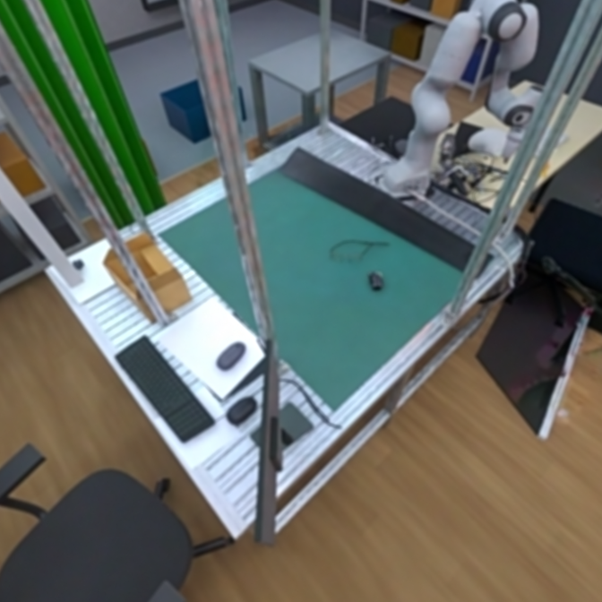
[request] What's the length of the vector from the surface at column 330, row 368 to the black keyboard located at column 147, row 359? Use metres. Digits only.
[reply] 0.57
[request] Work out how far the black keyboard located at column 147, row 359 is from the camera's viewpoint. Use metres. Digits only.
[reply] 1.26
[request] Seen from the camera, which is farther off, the surface at column 330, row 368 or the surface at column 444, row 364?
[reply] surface at column 444, row 364
[request] Which is further into the scene, the surface at column 220, row 397 or the surface at column 369, row 573?
[reply] surface at column 369, row 573
